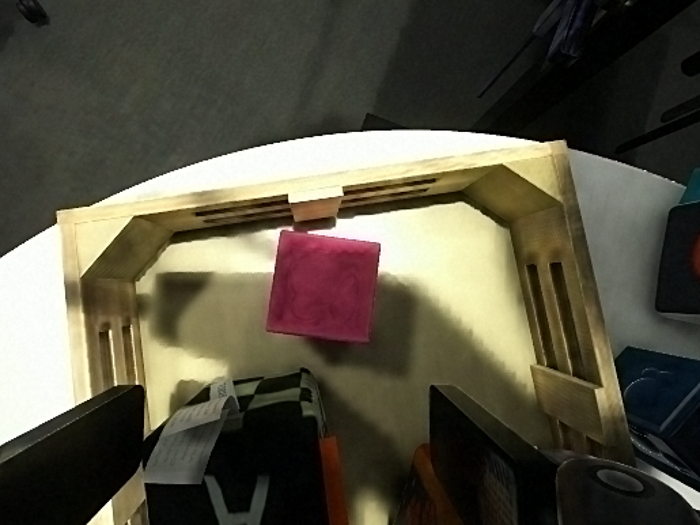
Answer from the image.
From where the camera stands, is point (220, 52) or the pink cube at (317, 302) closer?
The pink cube at (317, 302).

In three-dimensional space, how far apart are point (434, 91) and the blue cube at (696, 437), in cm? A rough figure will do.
109 centimeters.

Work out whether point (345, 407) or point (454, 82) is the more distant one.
Point (454, 82).

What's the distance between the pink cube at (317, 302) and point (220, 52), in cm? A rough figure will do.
115 centimeters.

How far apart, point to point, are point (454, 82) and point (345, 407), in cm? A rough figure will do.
115 centimeters.

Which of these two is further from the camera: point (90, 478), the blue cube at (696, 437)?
The blue cube at (696, 437).

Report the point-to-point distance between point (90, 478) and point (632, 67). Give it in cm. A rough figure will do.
163 centimeters.

